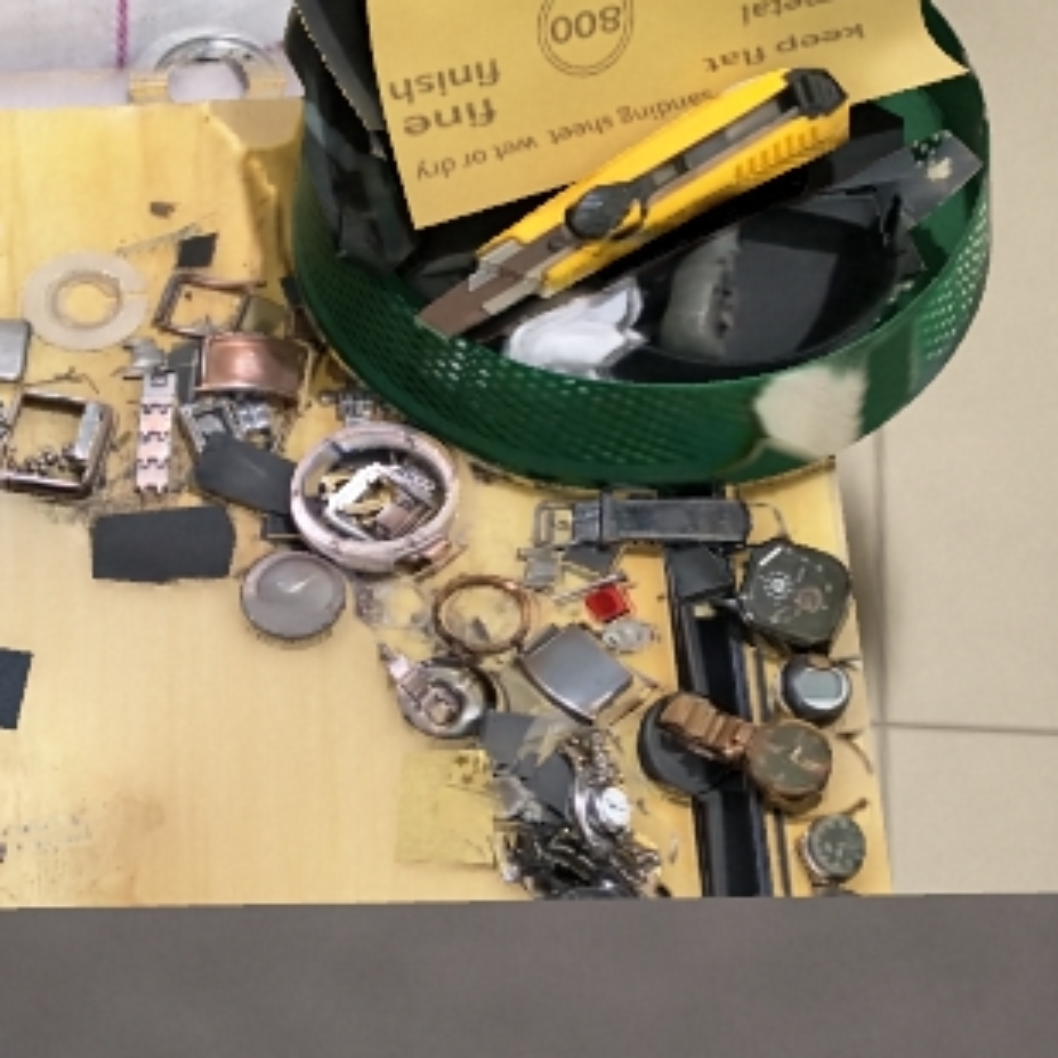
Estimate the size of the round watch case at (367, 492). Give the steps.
Physical span: about 6.3 cm
Endpoints: (294, 478), (458, 510)
Apparent span = sqrt((458 - 294)^2 + (510 - 478)^2) = 167 px
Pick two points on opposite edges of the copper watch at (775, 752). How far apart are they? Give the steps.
Physical span: about 6.2 cm
Endpoints: (686, 695), (825, 784)
Apparent span = sqrt((825 - 686)^2 + (784 - 695)^2) = 165 px
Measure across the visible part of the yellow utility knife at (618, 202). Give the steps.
Physical span: about 17.5 cm
Endpoints: (441, 295), (842, 85)
Apparent span = sqrt((842 - 441)^2 + (295 - 85)^2) = 453 px
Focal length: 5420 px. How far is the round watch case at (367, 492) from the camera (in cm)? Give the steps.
Depth = focal length * physical span / apparent span = 5420 * 6.3 / 167 = 204.5 cm
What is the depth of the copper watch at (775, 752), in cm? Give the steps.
Depth = focal length * physical span / apparent span = 5420 * 6.2 / 165 = 203.7 cm
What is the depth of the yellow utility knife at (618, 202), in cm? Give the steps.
Depth = focal length * physical span / apparent span = 5420 * 17.5 / 453 = 209.4 cm
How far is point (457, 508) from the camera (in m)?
2.036
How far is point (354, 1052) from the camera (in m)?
1.301
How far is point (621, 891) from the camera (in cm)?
191.4
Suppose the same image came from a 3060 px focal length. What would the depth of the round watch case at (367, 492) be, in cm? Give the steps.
Depth = focal length * physical span / apparent span = 3060 * 6.3 / 167 = 115.4 cm
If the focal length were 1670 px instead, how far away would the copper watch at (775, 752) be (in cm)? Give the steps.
Depth = focal length * physical span / apparent span = 1670 * 6.2 / 165 = 62.8 cm
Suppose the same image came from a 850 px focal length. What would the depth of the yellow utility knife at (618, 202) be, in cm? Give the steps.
Depth = focal length * physical span / apparent span = 850 * 17.5 / 453 = 32.8 cm
